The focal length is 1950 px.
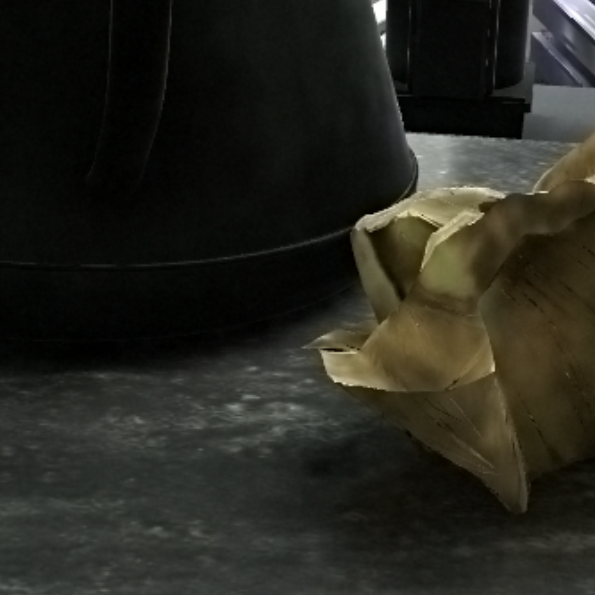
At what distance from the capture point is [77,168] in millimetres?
396

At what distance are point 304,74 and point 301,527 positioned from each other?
114 millimetres

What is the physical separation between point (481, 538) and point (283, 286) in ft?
0.311

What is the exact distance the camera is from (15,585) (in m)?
0.321

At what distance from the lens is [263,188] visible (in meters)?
0.409

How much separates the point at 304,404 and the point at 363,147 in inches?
2.77

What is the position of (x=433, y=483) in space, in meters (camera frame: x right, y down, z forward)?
(0.025, 0.034, 0.357)

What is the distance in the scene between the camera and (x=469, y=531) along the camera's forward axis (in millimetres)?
340

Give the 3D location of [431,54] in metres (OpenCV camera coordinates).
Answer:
(0.052, -0.093, 0.758)

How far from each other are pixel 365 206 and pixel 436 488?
94mm

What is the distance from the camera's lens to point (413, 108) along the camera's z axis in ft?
2.537

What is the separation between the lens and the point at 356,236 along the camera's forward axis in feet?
1.209

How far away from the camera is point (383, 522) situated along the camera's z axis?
343mm

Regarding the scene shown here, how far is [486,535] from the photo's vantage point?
0.339 meters
